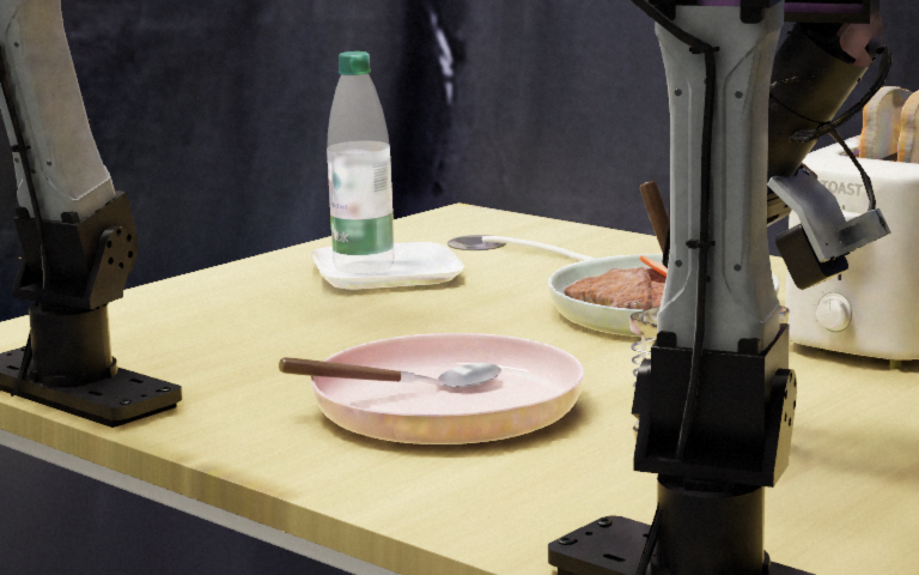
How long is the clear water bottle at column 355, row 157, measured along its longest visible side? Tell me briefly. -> Estimated 0.6 feet.
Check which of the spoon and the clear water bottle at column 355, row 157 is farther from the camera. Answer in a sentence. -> The clear water bottle is further.
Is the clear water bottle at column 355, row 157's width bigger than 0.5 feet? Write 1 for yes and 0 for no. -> 0
